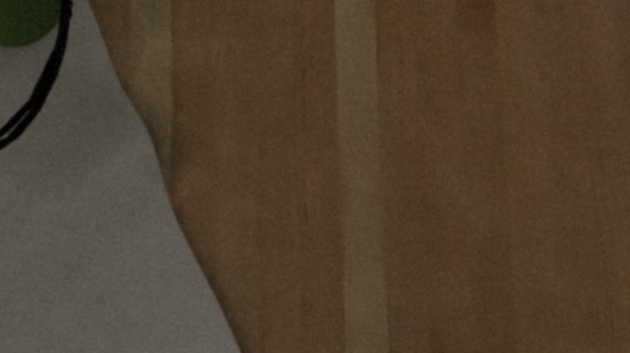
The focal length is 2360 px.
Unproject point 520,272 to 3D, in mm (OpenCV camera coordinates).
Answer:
(126, 59, 1465)

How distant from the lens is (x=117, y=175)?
4.763 ft

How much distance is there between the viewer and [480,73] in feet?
4.984

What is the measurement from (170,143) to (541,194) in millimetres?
234

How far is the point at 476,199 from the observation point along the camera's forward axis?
148.3 cm

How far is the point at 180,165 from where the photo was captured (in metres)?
1.476

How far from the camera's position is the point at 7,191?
1.449m

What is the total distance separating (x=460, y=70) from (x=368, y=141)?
0.079 metres

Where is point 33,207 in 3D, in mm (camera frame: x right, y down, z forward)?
(-172, 19, 1442)

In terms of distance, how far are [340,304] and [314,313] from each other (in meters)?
0.018

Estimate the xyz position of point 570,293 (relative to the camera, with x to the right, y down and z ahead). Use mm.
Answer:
(157, 72, 1462)

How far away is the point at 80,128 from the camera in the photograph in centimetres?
147.2

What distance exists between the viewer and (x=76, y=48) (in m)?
1.501

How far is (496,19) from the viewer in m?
1.536

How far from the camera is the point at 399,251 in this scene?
1464mm

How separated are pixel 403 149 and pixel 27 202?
0.787 ft
